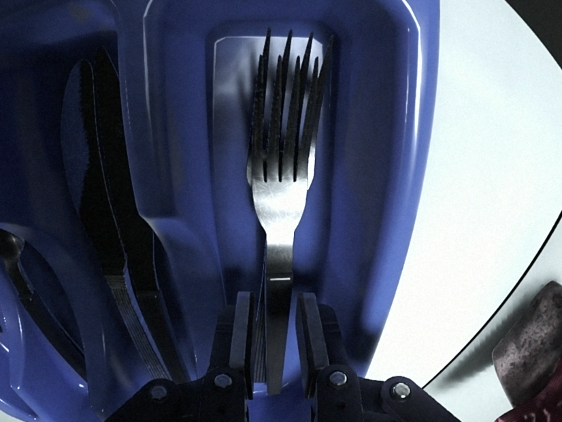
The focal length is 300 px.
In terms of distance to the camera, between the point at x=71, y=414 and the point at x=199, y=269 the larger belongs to the point at x=71, y=414.
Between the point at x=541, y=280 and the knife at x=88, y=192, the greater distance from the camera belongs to the point at x=541, y=280.
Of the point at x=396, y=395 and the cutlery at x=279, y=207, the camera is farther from the cutlery at x=279, y=207.
